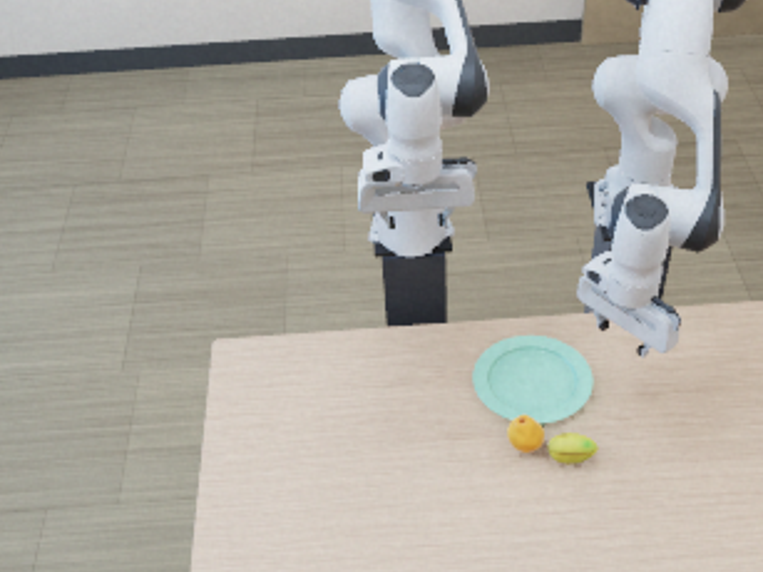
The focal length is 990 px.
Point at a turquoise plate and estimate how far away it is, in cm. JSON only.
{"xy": [525, 389], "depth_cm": 202.8}
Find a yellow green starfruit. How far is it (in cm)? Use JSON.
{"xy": [562, 446], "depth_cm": 186.5}
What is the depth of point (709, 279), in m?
3.233
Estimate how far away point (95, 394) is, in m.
2.985
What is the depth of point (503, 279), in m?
3.266
